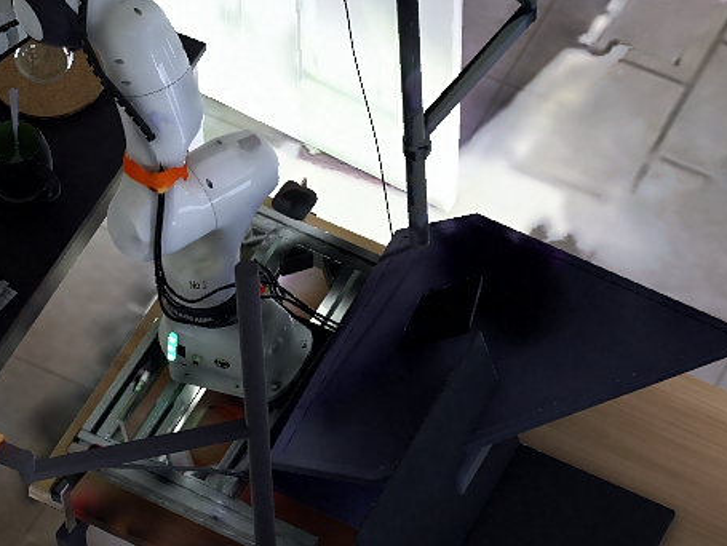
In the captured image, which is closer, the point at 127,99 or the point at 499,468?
the point at 127,99

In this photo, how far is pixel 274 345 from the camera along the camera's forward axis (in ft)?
14.046

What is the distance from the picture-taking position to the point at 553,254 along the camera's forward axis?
433.2 cm

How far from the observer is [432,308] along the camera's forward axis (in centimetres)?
424.9

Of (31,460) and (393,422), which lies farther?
(393,422)

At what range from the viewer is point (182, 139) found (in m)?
3.997

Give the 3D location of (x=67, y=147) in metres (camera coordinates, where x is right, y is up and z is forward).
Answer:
(-0.454, 0.193, 4.621)

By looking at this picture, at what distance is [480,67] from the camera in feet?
13.846

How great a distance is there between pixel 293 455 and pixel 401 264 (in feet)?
1.169

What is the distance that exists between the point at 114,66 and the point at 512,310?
2.339 ft

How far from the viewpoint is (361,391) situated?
420.7cm

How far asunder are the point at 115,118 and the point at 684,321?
97.3 centimetres

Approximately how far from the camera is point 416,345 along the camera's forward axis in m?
4.234

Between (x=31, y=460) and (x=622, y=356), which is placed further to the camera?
(x=622, y=356)

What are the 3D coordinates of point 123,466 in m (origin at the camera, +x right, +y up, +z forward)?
(-0.308, -0.250, 3.877)

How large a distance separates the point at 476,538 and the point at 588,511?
16.4cm

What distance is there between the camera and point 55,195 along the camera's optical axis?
14.777 ft
